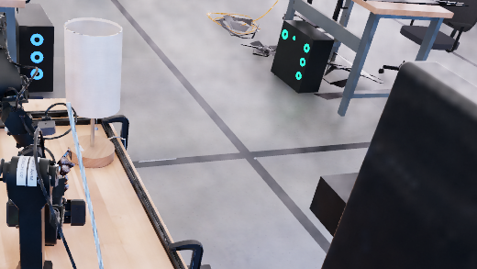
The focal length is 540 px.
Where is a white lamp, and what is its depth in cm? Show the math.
Location: (98, 59)
Edges: (93, 17), (93, 168)
Span in pixels = 168 - 17 = 151 px
Physical span ≈ 43.8 cm
Depth = focal length * physical span / span in pixels = 540 * 43.8 / 151 = 156.6 cm
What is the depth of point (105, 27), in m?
1.562
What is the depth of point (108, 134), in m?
1.806
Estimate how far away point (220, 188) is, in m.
3.225
